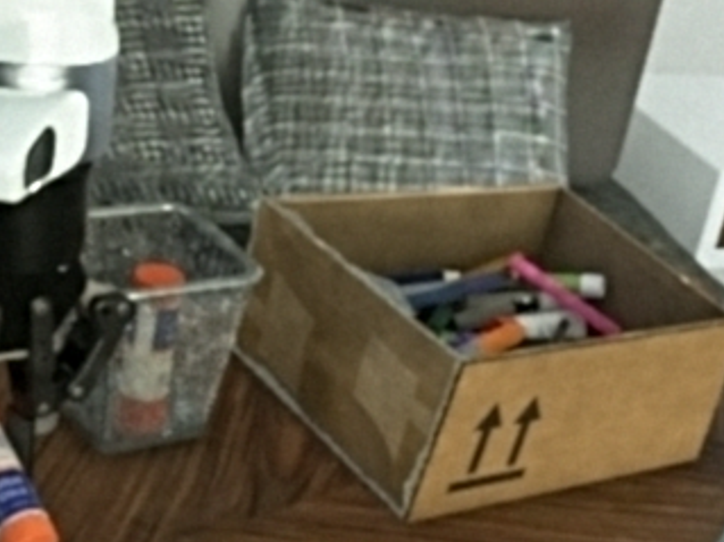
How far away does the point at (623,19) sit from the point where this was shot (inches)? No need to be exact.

104 in.

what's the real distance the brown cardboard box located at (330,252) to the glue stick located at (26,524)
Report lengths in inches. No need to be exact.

10 in.

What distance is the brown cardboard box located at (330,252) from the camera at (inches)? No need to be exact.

38 in.

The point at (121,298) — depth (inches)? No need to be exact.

33 in.

